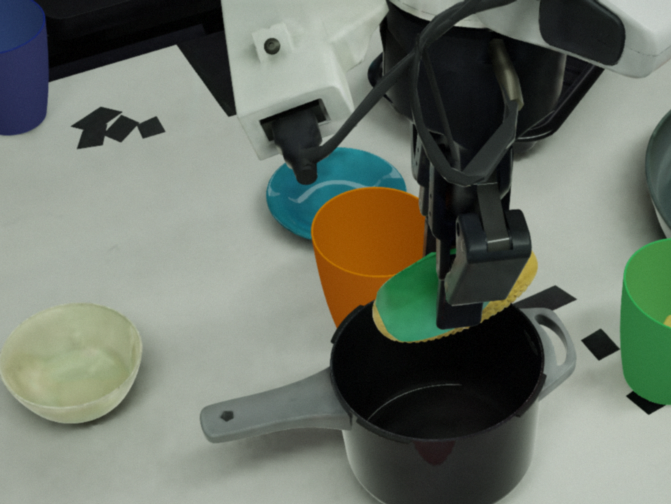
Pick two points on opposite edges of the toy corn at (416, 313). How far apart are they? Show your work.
Actual span ≈ 3.6 cm
Edges: (398, 272), (428, 339)
Apparent span = √((428 - 398)² + (339 - 272)²) = 73 px
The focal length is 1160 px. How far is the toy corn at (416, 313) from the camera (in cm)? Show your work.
Depth = focal length × actual span / apparent span = 1160 × 3.6 / 73 = 57.2 cm
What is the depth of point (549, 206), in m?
0.822
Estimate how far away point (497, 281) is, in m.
0.493
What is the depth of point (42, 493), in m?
0.656
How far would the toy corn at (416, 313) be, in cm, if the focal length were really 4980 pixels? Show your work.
Depth = focal length × actual span / apparent span = 4980 × 3.6 / 73 = 245.6 cm
